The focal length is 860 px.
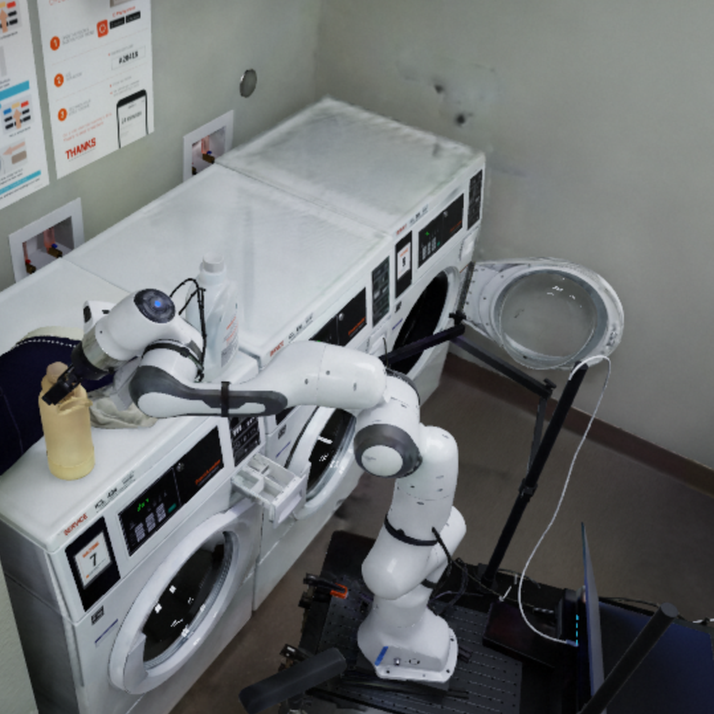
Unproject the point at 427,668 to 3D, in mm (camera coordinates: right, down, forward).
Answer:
(151, 673, 1854)

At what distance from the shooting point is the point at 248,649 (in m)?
2.713

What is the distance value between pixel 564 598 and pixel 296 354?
3.272ft

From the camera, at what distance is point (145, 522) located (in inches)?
72.85

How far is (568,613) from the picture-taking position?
1982mm

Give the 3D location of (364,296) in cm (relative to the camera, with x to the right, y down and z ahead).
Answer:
(2.1, -17.5, 249.7)

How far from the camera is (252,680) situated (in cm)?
263.7

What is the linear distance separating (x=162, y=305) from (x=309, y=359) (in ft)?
0.848

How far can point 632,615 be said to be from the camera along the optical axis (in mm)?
1978

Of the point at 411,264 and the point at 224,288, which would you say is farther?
the point at 411,264

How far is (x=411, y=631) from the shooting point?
179.7 centimetres

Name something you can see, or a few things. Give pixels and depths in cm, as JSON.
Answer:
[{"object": "washing machine door", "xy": [160, 635], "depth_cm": 227.3}, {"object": "washer detergent drawer", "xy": [290, 492], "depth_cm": 212.2}]

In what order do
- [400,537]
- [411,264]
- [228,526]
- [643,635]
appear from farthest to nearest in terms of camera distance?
[411,264] → [228,526] → [400,537] → [643,635]

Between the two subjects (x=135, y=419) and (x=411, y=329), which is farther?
(x=411, y=329)

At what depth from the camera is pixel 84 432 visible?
5.435 feet

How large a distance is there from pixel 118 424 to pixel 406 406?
2.293 ft

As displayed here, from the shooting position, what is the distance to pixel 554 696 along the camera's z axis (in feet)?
6.191

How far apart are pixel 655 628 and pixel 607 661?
2.150 ft
